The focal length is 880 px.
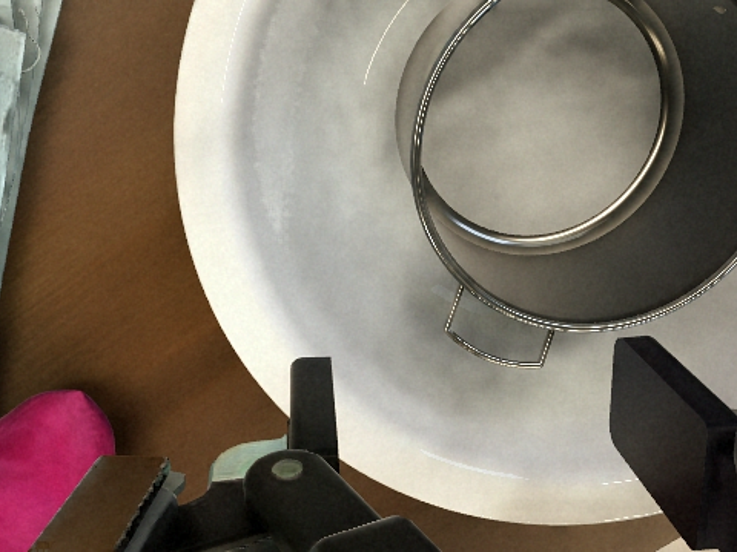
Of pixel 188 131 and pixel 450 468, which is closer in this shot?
pixel 188 131

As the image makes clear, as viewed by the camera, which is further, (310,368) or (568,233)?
(568,233)

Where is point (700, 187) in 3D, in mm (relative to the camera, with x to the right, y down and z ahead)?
(96, -26, 257)

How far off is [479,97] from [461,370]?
85 mm

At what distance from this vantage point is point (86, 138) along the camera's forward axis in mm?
275

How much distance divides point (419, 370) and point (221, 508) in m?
0.15

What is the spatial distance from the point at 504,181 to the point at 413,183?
0.08m

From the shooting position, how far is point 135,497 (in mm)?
104

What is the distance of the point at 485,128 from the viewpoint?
278 mm

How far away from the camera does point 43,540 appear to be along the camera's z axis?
0.10 metres

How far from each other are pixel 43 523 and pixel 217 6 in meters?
0.17

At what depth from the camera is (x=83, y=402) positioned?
0.907 feet

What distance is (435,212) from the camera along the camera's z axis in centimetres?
28.2

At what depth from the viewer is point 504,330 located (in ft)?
0.95

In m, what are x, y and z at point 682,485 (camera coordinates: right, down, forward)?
(0.049, 0.033, 0.140)

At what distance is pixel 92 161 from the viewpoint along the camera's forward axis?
27.7cm
